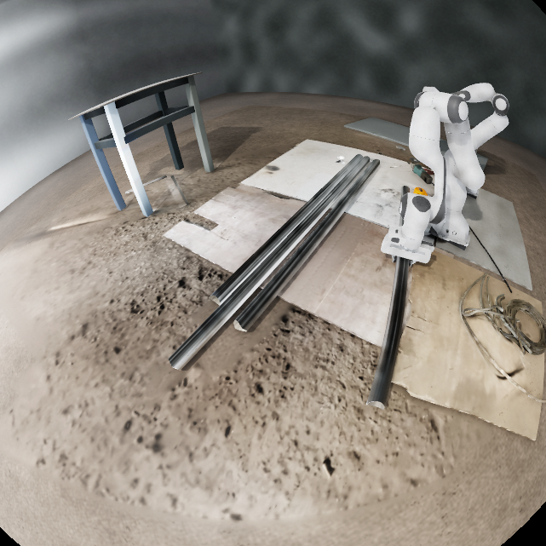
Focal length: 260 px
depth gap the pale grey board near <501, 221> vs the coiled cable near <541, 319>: 45 cm
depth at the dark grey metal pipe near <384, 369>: 65 cm
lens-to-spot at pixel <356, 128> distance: 214 cm
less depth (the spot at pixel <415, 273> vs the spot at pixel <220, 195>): The spot at pixel <415, 273>
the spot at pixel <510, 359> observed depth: 61 cm
